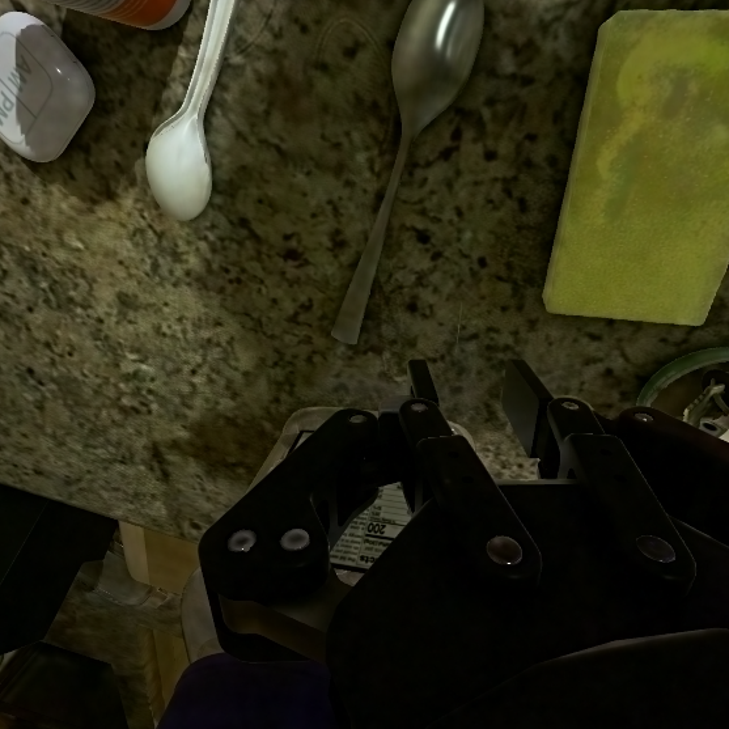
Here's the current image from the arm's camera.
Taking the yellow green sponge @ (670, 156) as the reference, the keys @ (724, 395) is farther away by 4.3 centimeters.
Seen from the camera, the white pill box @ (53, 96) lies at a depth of 20.2 centimeters.
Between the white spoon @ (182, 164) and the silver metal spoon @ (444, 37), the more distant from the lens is the white spoon.
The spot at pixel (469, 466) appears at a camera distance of 9.1 centimeters.
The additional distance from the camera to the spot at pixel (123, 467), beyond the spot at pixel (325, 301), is 11.7 centimeters.
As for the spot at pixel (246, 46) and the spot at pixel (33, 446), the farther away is the spot at pixel (33, 446).
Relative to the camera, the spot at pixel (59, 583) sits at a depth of 51.5 centimeters.
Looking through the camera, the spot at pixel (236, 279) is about 25.2 centimeters away.
